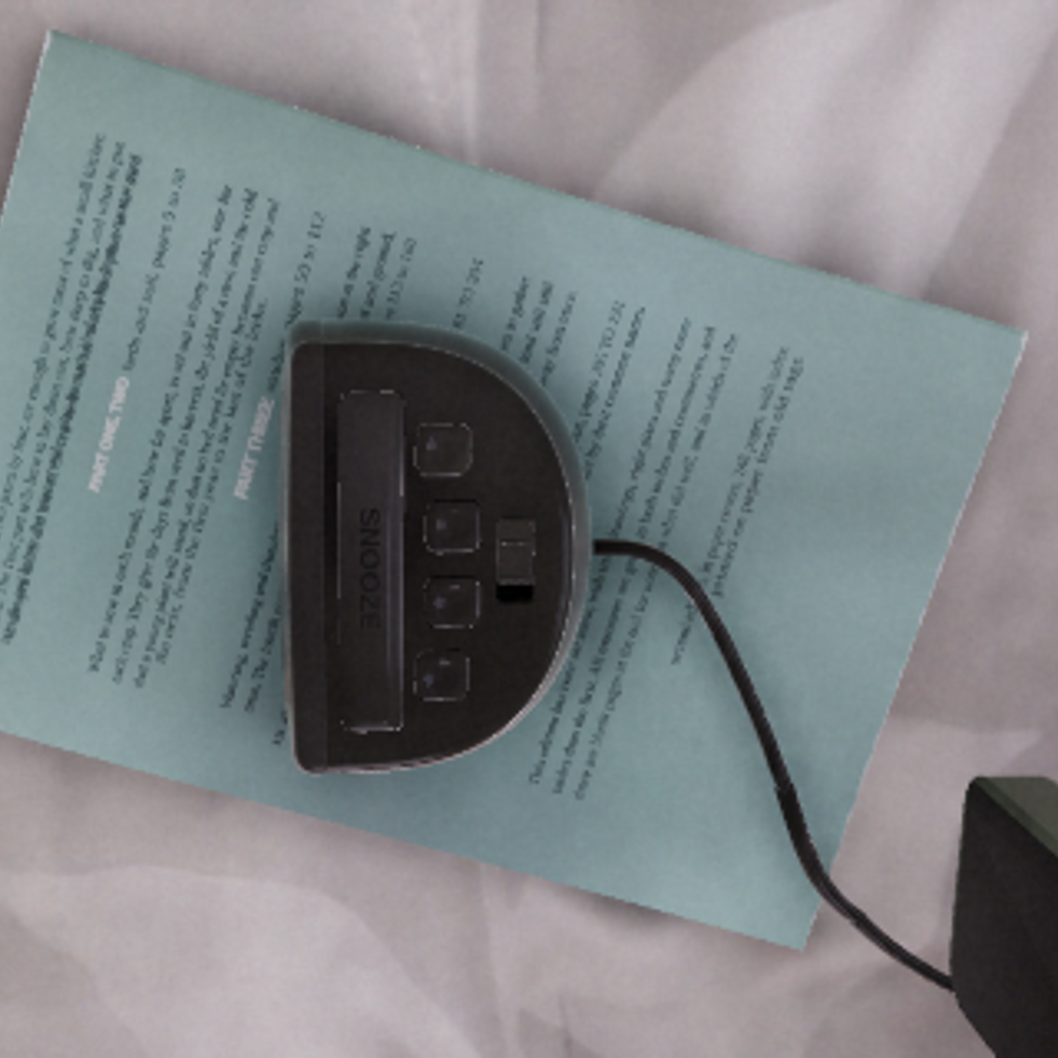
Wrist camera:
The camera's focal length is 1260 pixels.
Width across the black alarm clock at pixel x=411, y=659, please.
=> 0.066 m.
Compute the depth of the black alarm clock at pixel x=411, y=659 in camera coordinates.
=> 0.258 m.
